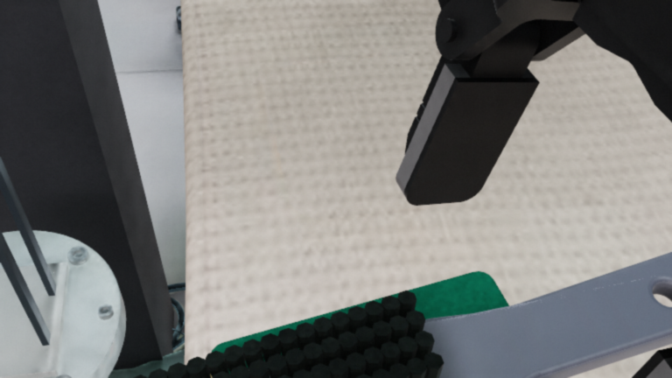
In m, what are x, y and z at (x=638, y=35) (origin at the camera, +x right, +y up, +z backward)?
(0.047, 0.024, -0.119)

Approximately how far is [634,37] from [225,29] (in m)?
0.43

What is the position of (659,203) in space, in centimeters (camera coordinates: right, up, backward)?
(18.0, -0.8, -42.7)

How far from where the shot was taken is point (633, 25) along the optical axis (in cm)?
12.0

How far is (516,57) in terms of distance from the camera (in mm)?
165

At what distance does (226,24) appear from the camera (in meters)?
0.53

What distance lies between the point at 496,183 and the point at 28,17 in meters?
0.42

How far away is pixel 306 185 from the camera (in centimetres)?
43.0

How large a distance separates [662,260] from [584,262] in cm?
13.9

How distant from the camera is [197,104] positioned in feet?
1.55

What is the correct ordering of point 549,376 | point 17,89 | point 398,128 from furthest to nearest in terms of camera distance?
point 17,89
point 398,128
point 549,376

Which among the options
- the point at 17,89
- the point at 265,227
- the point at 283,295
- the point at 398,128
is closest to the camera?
the point at 283,295

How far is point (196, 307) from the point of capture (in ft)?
1.23

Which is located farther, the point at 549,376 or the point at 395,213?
the point at 395,213

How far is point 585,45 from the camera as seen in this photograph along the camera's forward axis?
52.3cm

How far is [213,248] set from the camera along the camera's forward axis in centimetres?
39.9

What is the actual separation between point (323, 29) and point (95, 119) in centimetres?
29.9

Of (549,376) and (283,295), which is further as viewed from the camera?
(283,295)

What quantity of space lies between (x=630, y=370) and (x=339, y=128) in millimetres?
210

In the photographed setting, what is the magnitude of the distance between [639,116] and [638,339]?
0.879 feet

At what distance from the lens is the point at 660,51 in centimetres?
11.5

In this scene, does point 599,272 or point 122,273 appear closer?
point 599,272

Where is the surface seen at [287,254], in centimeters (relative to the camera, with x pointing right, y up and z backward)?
(-2.5, -3.4, -39.8)
